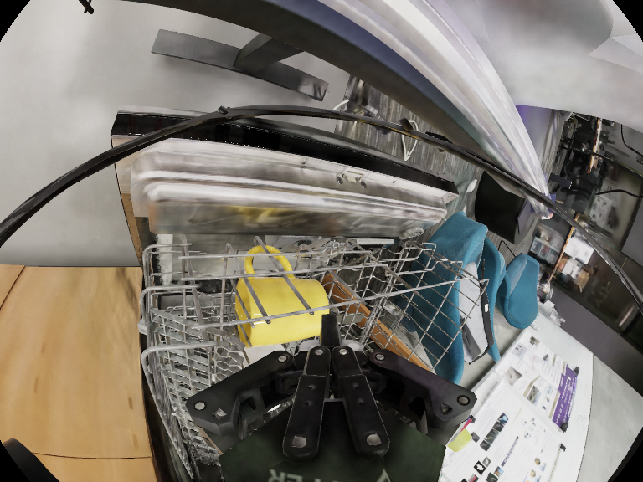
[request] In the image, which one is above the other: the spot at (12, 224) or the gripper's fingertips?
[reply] the spot at (12, 224)
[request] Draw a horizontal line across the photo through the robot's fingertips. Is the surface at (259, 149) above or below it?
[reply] above
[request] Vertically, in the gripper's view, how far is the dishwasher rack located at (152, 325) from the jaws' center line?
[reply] down: 2.4 centimeters
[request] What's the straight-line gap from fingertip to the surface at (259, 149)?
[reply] 19.0 centimeters
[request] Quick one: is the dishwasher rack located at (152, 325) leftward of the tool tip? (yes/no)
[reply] yes
